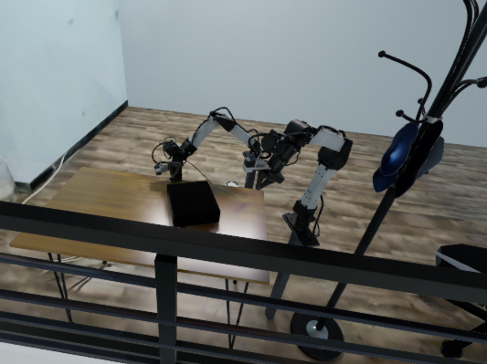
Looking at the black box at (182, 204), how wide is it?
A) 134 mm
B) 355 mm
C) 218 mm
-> C)
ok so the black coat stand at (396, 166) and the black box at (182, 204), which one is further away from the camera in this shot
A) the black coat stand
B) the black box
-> B)
